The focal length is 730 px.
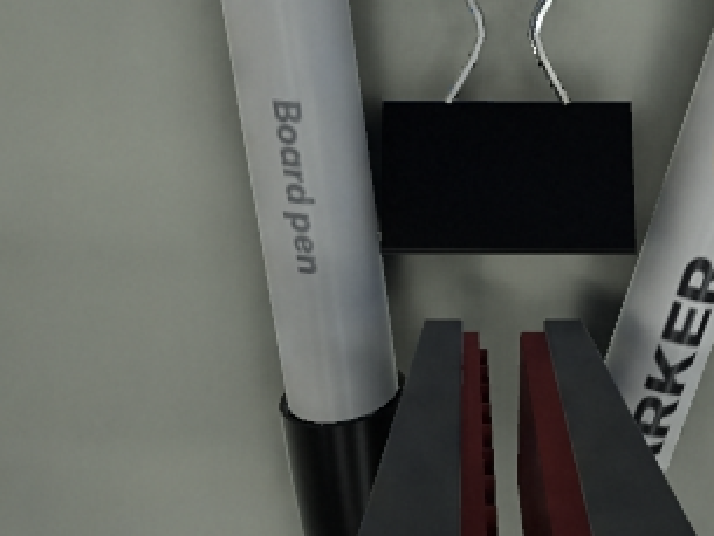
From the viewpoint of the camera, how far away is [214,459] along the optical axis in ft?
0.43

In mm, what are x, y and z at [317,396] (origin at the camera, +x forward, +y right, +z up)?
(103, -5, -17)

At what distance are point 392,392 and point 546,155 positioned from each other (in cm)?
4.0

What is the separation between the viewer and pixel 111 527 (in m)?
0.14

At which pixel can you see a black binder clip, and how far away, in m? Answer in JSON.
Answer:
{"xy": [518, 207], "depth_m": 0.095}

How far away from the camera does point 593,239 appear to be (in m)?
0.09

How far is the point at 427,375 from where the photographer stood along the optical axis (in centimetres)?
7.8

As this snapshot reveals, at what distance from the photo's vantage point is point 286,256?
0.10 meters

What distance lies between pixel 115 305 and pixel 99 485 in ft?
0.11

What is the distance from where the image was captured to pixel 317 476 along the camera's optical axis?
0.11 metres

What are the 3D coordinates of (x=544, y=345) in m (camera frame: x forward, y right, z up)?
(0.084, 0.022, -0.009)

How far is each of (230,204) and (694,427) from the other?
83 millimetres

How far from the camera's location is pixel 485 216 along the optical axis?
9.6cm

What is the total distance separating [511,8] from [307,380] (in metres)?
0.06

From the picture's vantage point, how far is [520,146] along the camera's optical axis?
0.10 metres
